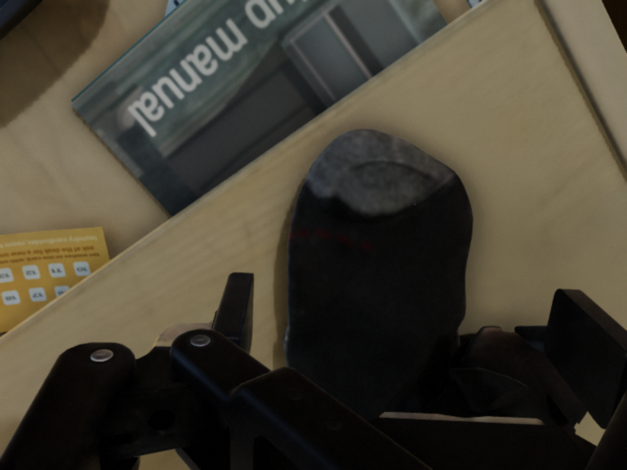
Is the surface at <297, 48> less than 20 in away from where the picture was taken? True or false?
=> true
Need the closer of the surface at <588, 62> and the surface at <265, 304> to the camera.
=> the surface at <588, 62>
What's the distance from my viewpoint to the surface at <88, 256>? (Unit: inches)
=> 10.3 in
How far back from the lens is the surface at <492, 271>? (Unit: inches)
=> 9.1 in
